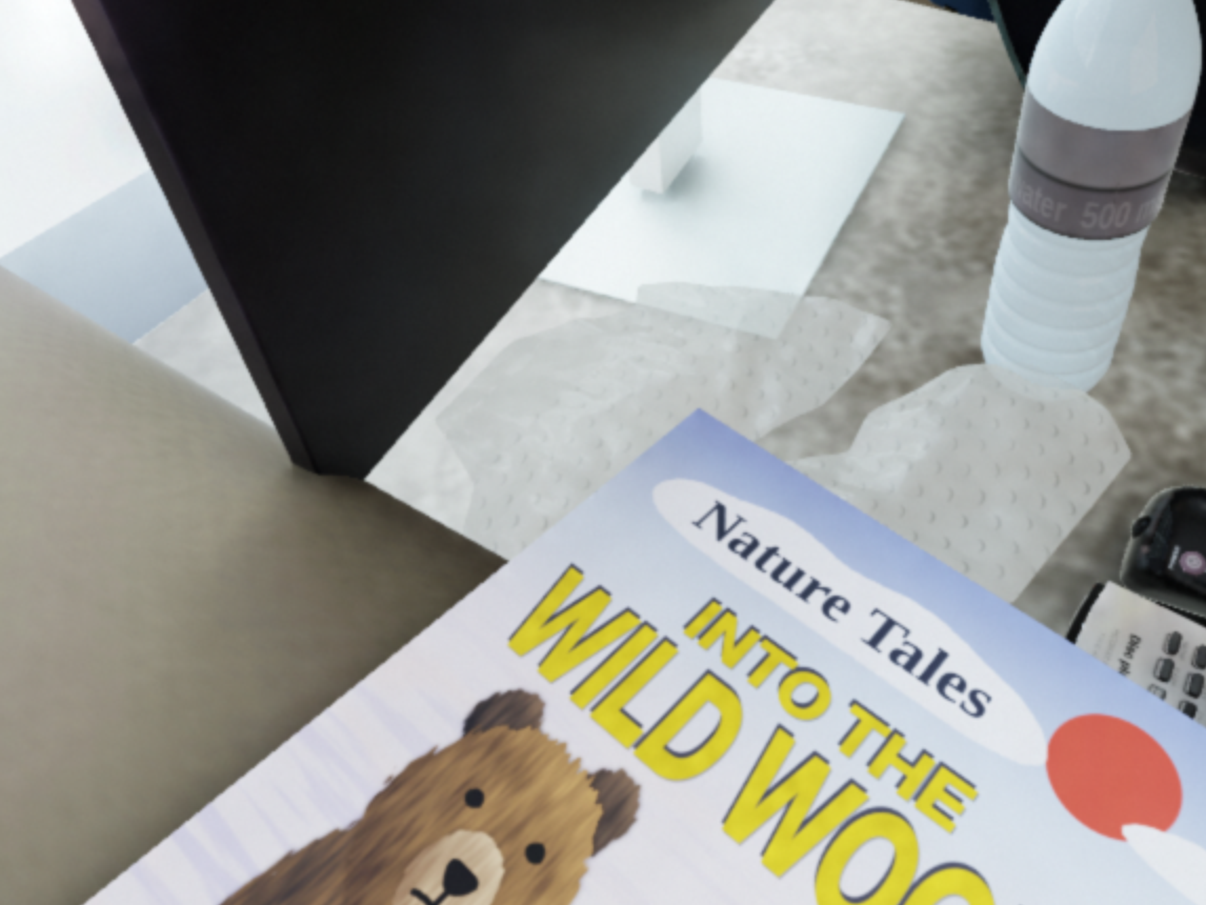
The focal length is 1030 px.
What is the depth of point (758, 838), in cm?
17.7
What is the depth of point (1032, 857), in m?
0.177
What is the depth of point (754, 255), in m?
0.506
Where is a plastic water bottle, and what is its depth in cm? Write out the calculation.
Position in the image: (1070, 148)
Opposite edges: (1012, 161), (1165, 192)
Span in the image = sqrt((1165 - 1012)**2 + (192 - 161)**2) = 156 px
Real span ~ 5.3 cm
Depth = focal length * real span / span in the image = 1030 * 5.3 / 156 = 35.0 cm
